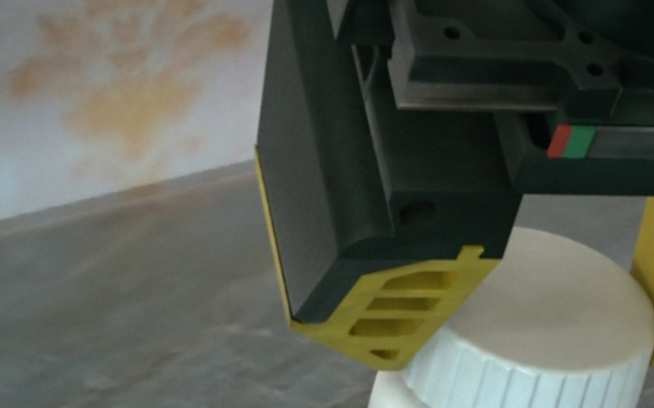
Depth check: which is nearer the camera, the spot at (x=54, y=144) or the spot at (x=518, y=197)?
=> spot at (x=518, y=197)
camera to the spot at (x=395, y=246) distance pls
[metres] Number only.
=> 0.565
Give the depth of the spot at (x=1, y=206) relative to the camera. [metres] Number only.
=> 0.955
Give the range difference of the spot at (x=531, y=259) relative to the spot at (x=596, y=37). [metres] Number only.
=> 0.089
